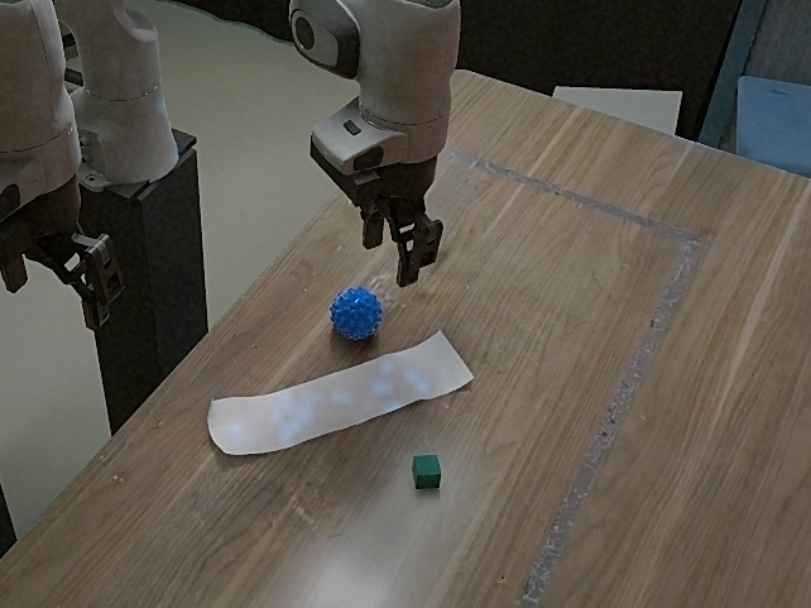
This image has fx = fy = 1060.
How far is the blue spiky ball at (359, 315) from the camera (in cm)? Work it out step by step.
Real size: about 6.3 cm
Endpoints: (333, 299), (377, 327)
Apparent size = sqrt((377 - 333)^2 + (327 - 299)^2) = 52 px
Distance = focal length * real size / apparent size = 1060 * 6.3 / 52 = 128.4 cm
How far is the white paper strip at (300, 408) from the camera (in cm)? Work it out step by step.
Real size: about 31.5 cm
Endpoints: (210, 436), (460, 359)
Apparent size = sqrt((460 - 210)^2 + (436 - 359)^2) = 262 px
Distance = focal length * real size / apparent size = 1060 * 31.5 / 262 = 127.4 cm
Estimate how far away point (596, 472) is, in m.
1.164
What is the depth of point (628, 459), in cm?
117.5
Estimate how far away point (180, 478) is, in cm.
116.9
